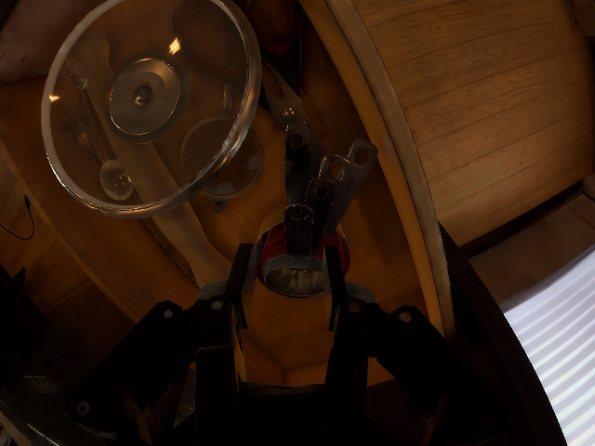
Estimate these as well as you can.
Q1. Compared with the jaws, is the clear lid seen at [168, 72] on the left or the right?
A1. left

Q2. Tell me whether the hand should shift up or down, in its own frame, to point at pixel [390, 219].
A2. down

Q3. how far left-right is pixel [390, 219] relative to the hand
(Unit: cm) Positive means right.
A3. +9.5

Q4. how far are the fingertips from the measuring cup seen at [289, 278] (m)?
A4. 0.118

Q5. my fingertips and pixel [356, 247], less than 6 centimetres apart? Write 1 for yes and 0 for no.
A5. 0

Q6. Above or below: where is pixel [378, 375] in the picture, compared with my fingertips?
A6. below

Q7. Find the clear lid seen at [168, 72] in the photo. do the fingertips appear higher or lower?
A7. lower

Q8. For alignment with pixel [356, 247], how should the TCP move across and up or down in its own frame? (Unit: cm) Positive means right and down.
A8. (+6.5, +7.4)

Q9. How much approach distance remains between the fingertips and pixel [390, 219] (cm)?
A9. 11.1

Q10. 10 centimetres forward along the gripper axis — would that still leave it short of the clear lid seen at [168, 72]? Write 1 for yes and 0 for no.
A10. 0

